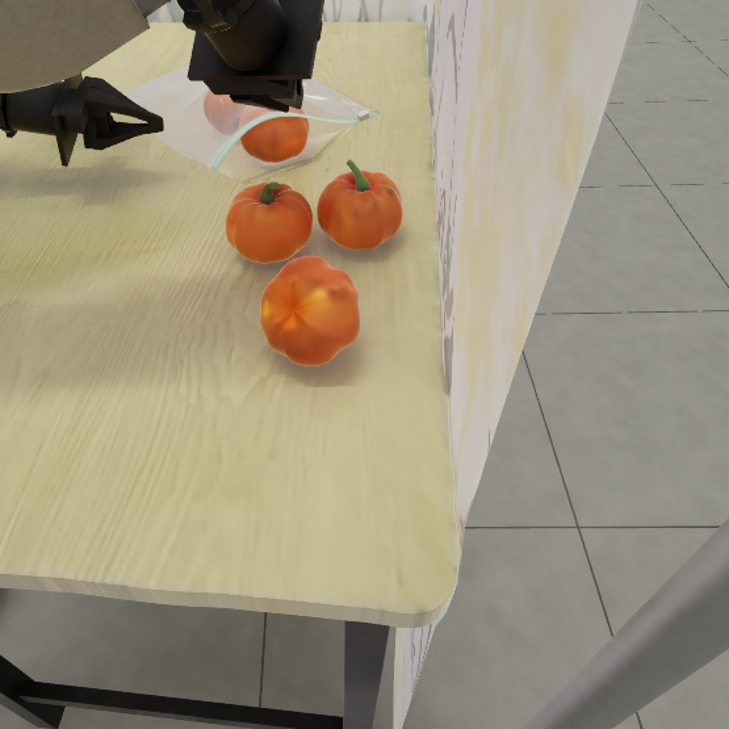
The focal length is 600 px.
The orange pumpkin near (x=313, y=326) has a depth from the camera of 44.2 cm.
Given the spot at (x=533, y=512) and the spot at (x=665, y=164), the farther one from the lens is the spot at (x=665, y=164).
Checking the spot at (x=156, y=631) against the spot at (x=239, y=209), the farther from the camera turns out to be the spot at (x=156, y=631).
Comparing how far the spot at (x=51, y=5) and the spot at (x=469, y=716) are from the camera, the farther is the spot at (x=469, y=716).
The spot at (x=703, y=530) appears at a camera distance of 123.7 cm.
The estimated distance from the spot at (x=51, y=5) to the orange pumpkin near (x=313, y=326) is 25.4 cm.
